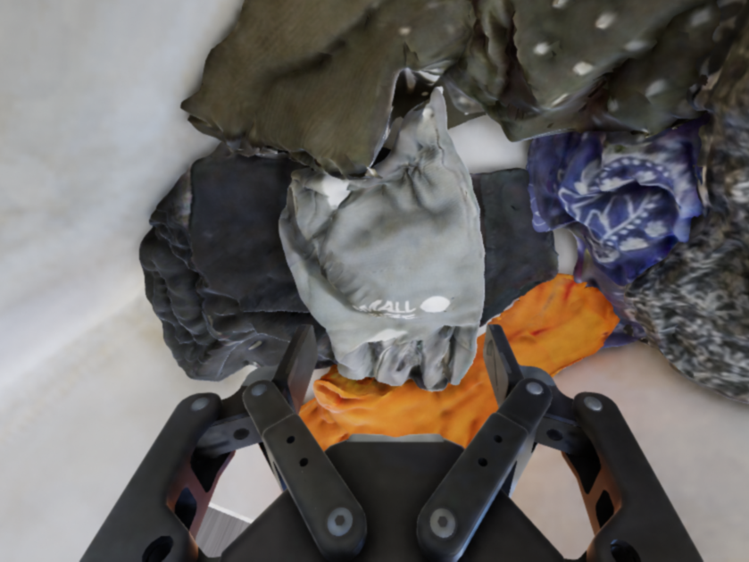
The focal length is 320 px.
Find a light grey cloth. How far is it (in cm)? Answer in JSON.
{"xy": [411, 306], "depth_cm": 15.9}
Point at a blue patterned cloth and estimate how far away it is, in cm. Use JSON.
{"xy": [643, 202], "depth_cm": 14.3}
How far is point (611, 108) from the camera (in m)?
0.118
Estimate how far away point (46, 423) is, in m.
0.174
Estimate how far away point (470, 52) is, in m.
0.123
